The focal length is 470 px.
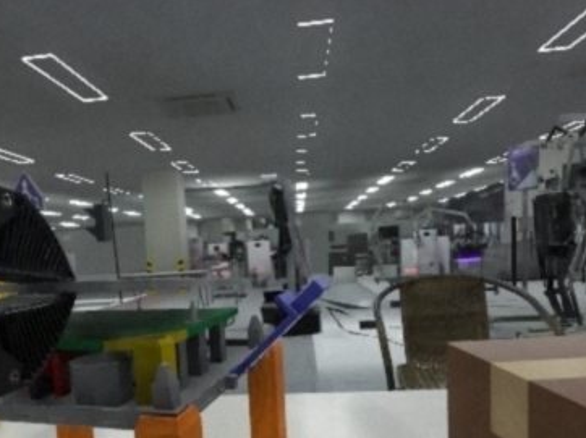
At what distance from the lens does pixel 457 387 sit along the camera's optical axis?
0.317 metres

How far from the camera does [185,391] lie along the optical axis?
0.195 metres

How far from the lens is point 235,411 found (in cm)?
53.4

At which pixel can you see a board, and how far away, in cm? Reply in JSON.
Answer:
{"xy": [162, 325], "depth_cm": 21.6}

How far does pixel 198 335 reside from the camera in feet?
0.728

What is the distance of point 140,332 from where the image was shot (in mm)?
200

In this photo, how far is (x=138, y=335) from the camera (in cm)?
19.2

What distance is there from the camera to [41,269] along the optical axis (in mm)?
161

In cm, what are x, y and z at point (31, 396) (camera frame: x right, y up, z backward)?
(-11.7, -8.0, -18.8)

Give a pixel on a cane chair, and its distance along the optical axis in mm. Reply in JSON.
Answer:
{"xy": [428, 306], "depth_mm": 1872}

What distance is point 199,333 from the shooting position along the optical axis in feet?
0.733

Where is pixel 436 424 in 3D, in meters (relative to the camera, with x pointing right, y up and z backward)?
(0.145, -0.219, -0.486)
